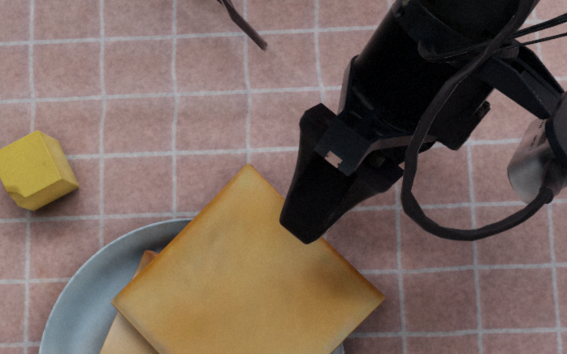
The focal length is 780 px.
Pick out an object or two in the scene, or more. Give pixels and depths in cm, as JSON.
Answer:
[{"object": "yellow block", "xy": [32, 170], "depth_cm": 46.2}]

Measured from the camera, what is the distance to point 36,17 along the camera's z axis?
0.512 meters

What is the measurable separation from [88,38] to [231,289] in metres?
0.193

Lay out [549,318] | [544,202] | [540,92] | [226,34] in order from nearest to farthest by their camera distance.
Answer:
1. [544,202]
2. [540,92]
3. [549,318]
4. [226,34]

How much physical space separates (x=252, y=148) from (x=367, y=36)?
10.4 centimetres

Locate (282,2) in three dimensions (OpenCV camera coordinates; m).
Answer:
(-0.001, -0.113, 0.505)

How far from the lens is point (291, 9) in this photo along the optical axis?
504 millimetres

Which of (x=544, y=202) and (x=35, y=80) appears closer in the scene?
(x=544, y=202)

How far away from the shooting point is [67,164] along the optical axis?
0.490 meters

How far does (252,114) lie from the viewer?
1.626ft

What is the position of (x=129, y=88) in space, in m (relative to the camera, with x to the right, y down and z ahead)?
(-0.099, -0.057, 0.502)

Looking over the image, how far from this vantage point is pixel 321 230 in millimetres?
402

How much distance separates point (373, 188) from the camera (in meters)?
0.361

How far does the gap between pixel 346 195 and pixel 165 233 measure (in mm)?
146

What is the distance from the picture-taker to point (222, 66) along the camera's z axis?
0.501m

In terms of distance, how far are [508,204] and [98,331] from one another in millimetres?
264

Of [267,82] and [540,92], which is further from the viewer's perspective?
[267,82]

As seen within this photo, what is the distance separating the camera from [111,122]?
49.9 cm
